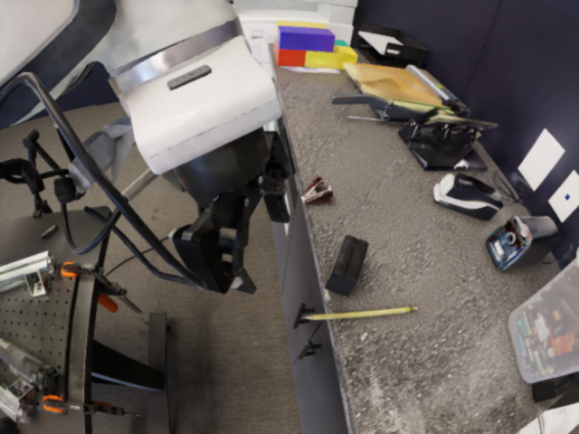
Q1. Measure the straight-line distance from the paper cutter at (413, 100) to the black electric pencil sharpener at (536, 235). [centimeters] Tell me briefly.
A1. Roughly 52.9 cm.

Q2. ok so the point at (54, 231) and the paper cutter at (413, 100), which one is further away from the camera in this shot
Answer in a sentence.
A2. My answer is the paper cutter at (413, 100).

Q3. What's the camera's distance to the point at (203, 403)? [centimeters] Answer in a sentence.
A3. The point at (203, 403) sits about 97.1 cm away.

